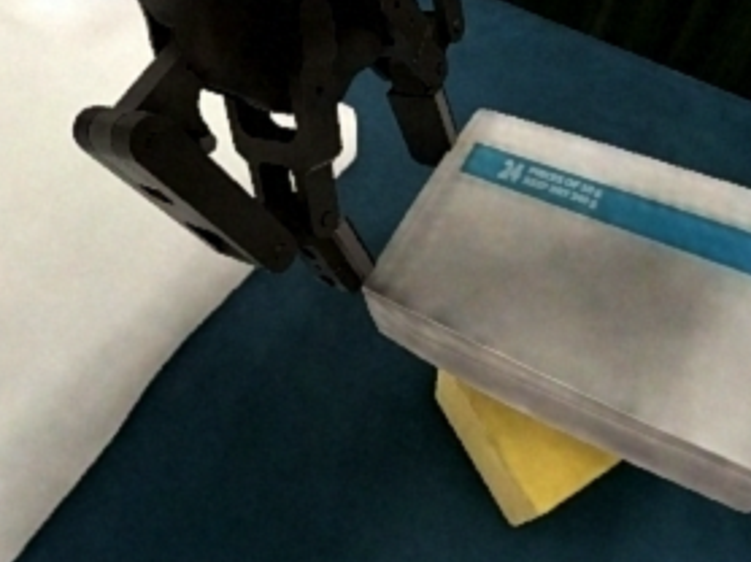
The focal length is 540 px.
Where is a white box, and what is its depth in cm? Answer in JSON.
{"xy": [703, 295], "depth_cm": 16.9}
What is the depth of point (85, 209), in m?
0.34
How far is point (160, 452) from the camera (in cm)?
27.2
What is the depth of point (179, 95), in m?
0.12
